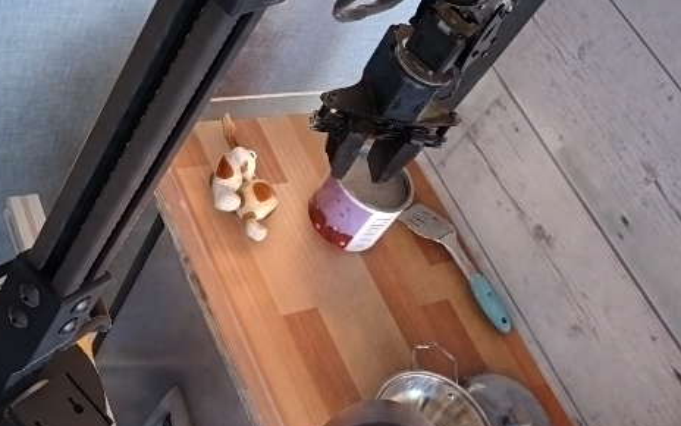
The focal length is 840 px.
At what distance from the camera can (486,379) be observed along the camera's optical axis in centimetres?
62.0

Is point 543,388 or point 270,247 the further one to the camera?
point 543,388

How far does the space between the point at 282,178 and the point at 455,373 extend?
0.20 metres

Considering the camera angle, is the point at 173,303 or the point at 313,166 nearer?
the point at 173,303

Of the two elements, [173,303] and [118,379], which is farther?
[118,379]

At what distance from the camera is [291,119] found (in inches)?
27.57

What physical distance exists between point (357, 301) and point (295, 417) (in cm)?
11.1

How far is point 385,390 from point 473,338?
0.13m

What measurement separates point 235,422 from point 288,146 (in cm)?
23.0

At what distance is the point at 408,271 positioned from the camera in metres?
0.66

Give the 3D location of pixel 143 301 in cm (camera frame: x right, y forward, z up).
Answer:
(-16.3, 68.9, -7.3)

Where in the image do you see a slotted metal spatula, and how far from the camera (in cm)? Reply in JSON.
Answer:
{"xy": [429, 228], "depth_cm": 68.0}

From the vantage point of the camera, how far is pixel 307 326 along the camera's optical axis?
23.05 inches

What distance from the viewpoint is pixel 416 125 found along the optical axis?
0.55 meters

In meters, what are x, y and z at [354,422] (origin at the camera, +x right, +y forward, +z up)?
(0.002, 0.122, -0.030)

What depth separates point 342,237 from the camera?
0.63m

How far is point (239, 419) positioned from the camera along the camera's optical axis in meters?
0.55

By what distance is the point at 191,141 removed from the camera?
63.6 cm
